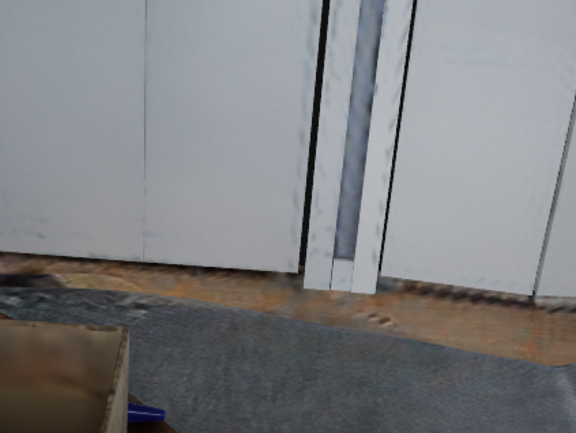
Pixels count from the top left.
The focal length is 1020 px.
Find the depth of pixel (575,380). ~1.47 meters
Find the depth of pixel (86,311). ~1.45 meters
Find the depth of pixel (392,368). ~1.41 meters
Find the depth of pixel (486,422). ~1.32 meters
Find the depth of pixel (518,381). ~1.43 meters
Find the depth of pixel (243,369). ~1.35 meters
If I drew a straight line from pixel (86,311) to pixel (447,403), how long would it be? ~0.52 meters
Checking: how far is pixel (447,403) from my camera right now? ~1.35 meters
